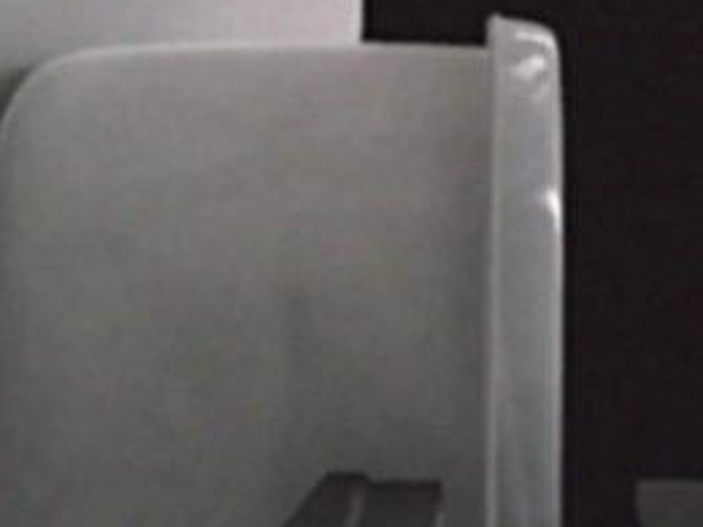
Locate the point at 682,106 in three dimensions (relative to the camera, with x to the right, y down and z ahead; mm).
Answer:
(249, -118, 1455)

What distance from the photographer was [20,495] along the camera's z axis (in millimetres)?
208

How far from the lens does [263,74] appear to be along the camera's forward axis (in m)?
0.215

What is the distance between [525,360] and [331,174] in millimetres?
28

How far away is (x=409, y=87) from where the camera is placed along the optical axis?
212 mm

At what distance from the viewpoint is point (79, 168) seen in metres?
0.208

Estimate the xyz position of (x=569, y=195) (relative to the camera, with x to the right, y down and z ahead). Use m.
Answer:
(0.162, -0.050, 1.453)

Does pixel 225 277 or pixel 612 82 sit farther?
pixel 612 82

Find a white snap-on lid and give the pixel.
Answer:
(517, 344)

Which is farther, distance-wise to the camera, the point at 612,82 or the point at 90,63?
the point at 612,82

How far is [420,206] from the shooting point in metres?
0.203

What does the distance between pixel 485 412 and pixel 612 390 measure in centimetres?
120.0

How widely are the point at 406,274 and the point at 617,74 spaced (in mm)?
1279

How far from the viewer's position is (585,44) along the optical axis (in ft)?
4.804

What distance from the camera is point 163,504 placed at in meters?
0.205

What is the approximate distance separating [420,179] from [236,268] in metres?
0.021

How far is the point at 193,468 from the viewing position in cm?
20.5
